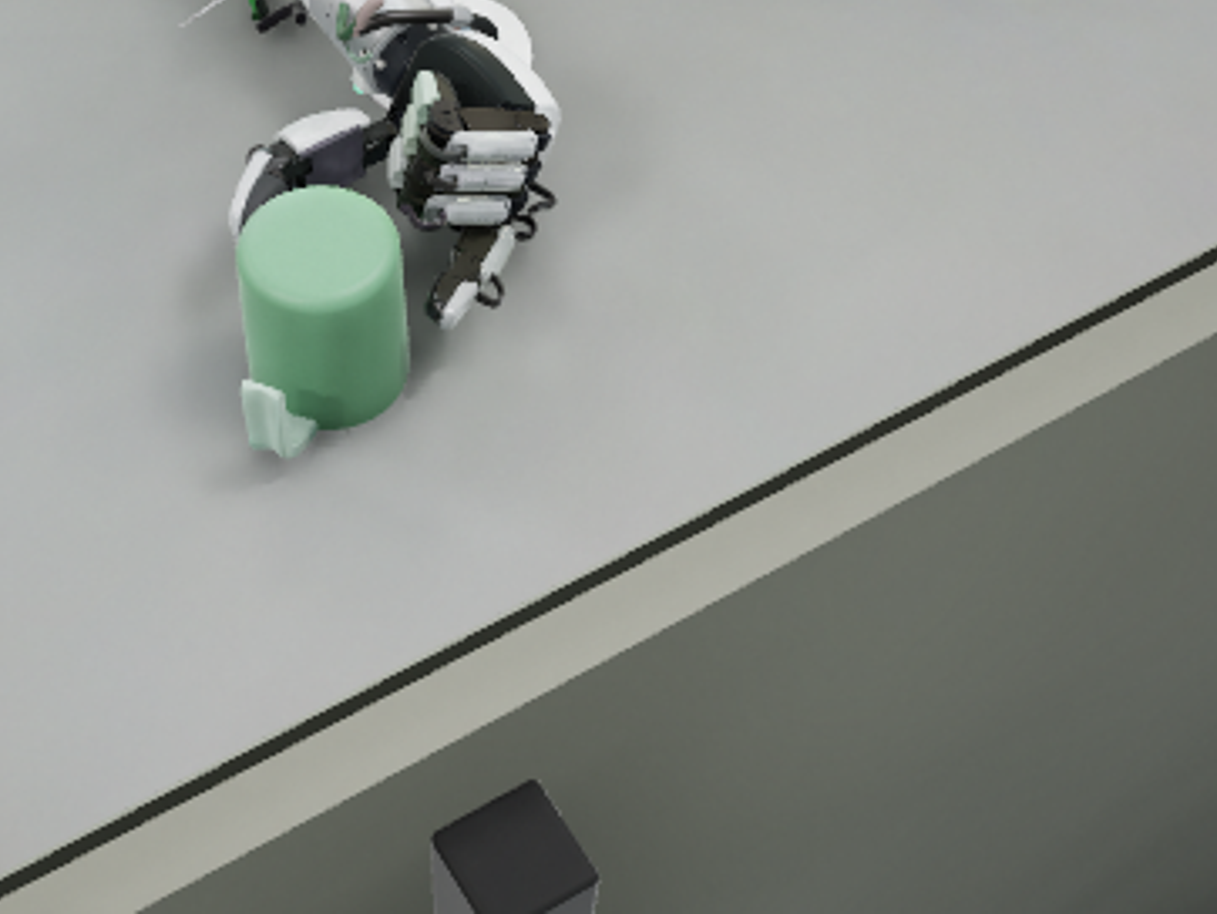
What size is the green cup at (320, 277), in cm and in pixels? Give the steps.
Physical size ≈ 12.8 cm
Edge pixels: (316, 184), (328, 429)
Size in the image = √((328 - 316)² + (429 - 184)²) = 245 px
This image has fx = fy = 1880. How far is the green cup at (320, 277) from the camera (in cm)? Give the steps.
Distance = focal length × physical size / size in the image = 1880 × 12.8 / 245 = 98.2 cm
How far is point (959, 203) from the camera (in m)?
1.06
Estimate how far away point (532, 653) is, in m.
0.35
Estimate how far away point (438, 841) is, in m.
0.37
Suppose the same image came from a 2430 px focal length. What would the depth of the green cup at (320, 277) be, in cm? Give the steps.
Distance = focal length × physical size / size in the image = 2430 × 12.8 / 245 = 127.0 cm
